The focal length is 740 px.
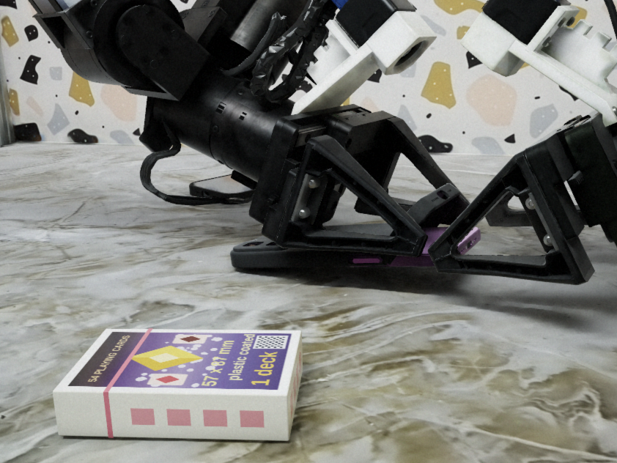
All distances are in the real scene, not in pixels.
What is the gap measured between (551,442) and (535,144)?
0.134m

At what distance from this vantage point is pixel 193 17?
483 mm

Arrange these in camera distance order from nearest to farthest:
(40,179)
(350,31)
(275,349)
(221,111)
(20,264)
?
1. (275,349)
2. (350,31)
3. (221,111)
4. (20,264)
5. (40,179)

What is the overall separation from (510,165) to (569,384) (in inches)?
3.96

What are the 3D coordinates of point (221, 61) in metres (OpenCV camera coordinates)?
(-0.057, -0.111, 0.482)

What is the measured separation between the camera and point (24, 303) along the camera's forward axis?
1.395ft

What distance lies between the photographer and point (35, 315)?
408 mm

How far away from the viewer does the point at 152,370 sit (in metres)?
0.295

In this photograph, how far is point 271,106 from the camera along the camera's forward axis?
45.7cm

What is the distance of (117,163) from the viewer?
85.3 centimetres

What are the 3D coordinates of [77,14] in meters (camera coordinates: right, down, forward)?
(-0.128, -0.120, 0.407)

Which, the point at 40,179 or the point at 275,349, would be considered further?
the point at 40,179

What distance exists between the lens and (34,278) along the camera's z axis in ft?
1.537

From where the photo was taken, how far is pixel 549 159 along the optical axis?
33.1cm

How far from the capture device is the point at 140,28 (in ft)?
1.383

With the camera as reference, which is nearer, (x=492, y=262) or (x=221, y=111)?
(x=492, y=262)

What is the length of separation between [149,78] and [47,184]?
35.6 cm

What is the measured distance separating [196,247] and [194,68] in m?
0.135

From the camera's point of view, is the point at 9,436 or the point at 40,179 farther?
the point at 40,179

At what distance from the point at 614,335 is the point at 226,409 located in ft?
0.657

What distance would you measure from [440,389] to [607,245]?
24.3cm

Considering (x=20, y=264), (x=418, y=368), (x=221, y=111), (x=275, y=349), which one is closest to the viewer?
(x=275, y=349)

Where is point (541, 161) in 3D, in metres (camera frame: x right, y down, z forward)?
(0.104, -0.031, 0.333)
